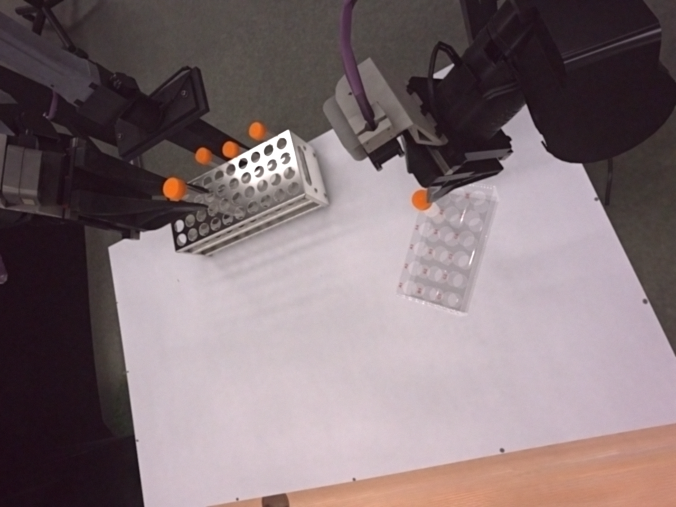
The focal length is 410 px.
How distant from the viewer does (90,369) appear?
1.57 metres

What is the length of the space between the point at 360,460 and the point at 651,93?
1.708 feet

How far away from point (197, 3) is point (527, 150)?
1764 millimetres

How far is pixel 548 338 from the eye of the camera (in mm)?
477

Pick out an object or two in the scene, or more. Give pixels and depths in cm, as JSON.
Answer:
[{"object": "silver metal tube rack", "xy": [256, 200], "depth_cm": 58.6}, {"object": "clear plastic tube rack", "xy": [441, 278], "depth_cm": 46.6}]

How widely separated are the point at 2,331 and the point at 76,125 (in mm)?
777

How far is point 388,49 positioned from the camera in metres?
1.35

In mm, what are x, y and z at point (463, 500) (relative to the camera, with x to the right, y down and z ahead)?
(158, 312, 512)

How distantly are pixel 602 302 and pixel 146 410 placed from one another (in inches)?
28.59

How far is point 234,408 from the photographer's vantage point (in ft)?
2.12

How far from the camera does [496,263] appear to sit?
0.51 m

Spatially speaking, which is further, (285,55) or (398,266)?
(285,55)

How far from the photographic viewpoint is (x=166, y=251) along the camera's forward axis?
752mm

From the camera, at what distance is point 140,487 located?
1.57 m

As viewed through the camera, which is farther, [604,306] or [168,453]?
[168,453]

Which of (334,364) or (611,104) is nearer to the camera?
(611,104)

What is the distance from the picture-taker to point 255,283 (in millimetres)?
661

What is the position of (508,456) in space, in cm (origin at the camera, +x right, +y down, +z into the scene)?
(20.9, 24.9, 49.8)
